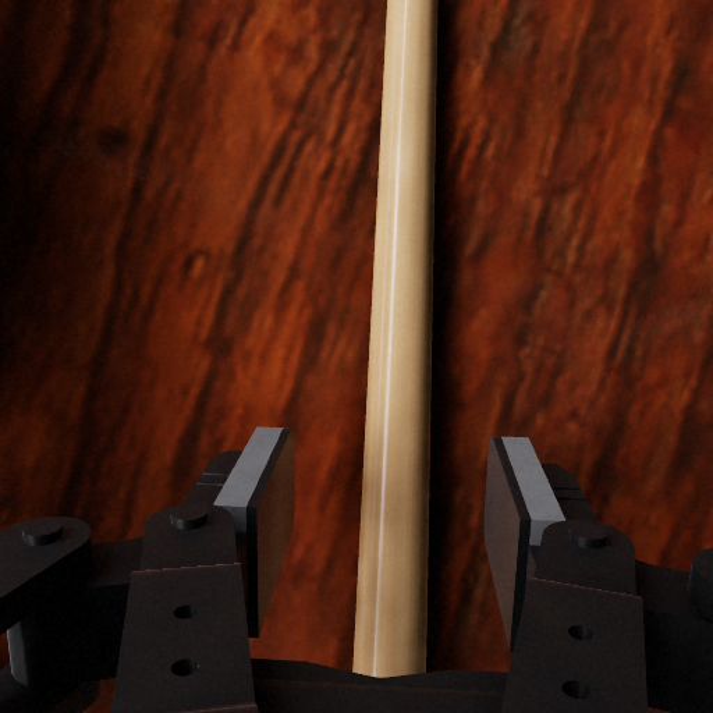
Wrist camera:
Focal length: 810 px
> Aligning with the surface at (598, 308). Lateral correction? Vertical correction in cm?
4.3 to the right / 2.9 up
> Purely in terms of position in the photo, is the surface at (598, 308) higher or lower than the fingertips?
higher
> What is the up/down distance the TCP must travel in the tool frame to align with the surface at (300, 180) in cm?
5.5 up
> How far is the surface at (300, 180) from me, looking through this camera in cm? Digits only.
17.6
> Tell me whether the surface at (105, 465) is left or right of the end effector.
left
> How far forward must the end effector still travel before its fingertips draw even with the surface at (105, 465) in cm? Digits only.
1.9
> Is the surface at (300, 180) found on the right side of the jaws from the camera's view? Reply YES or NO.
NO
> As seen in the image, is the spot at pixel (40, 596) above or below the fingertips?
below
